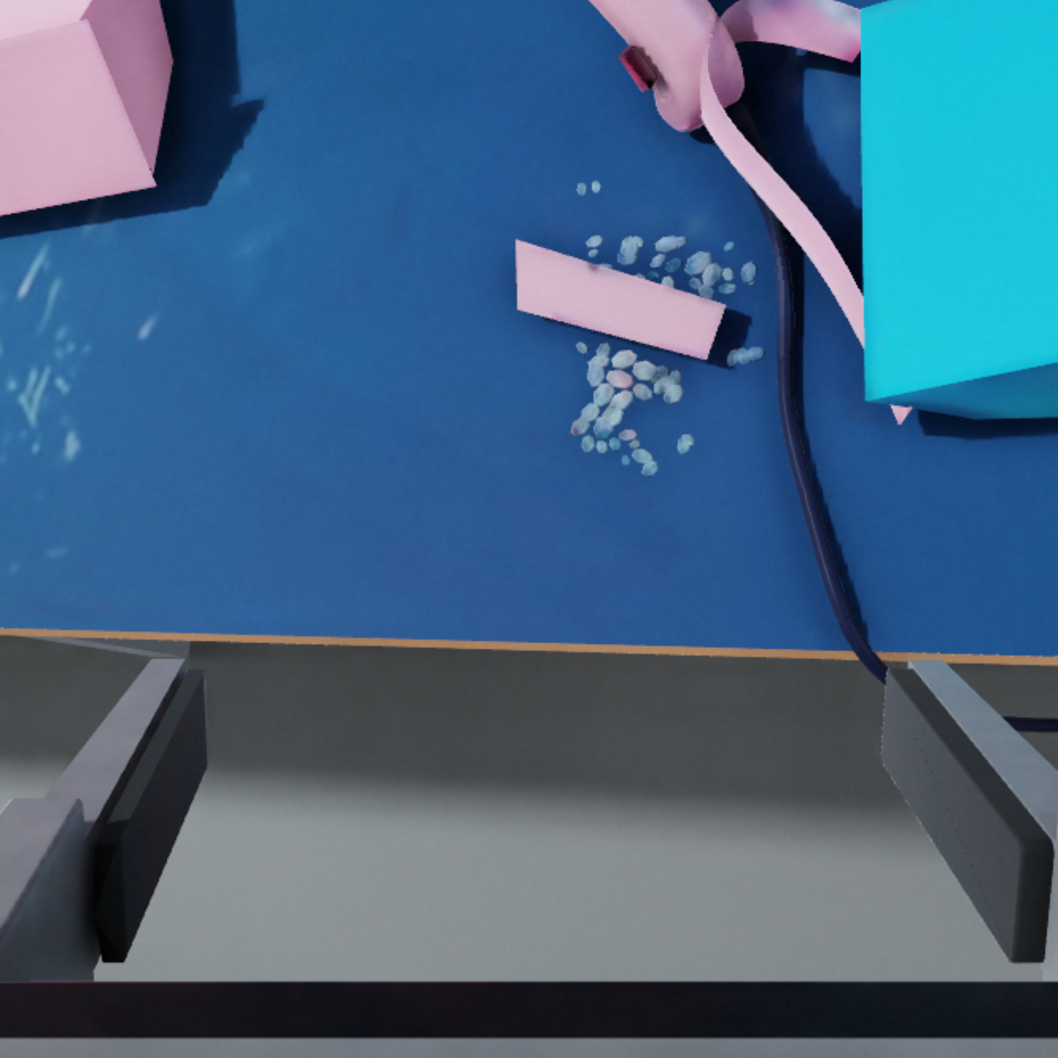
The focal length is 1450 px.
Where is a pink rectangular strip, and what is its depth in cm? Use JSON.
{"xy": [618, 314], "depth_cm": 40.2}
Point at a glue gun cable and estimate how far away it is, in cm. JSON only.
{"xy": [767, 213], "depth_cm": 39.4}
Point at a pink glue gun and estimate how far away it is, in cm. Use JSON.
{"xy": [670, 66], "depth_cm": 39.1}
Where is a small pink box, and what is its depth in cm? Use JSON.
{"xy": [54, 7], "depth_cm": 43.8}
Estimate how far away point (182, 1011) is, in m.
0.081
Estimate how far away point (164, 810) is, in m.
0.152
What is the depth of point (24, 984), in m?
0.083
